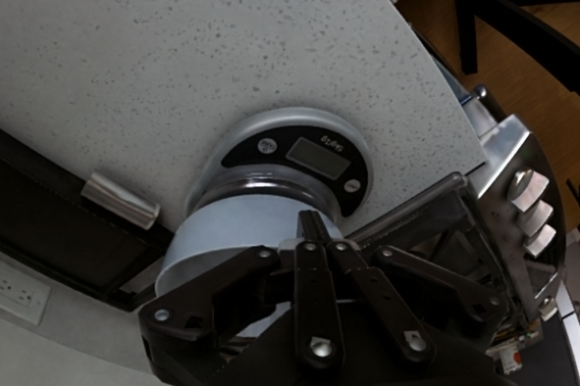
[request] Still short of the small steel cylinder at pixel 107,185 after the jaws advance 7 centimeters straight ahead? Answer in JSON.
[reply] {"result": true}
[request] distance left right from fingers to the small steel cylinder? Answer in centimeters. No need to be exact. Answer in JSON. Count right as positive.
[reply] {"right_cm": -17}
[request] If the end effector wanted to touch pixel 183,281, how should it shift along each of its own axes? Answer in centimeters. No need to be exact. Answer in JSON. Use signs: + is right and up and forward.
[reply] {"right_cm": -10, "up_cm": -12, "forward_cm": 11}
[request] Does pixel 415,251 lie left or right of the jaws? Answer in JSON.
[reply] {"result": "right"}
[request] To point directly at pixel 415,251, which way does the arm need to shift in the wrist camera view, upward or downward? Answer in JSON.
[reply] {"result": "down"}
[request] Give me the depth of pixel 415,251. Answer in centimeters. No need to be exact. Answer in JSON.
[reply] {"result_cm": 44}
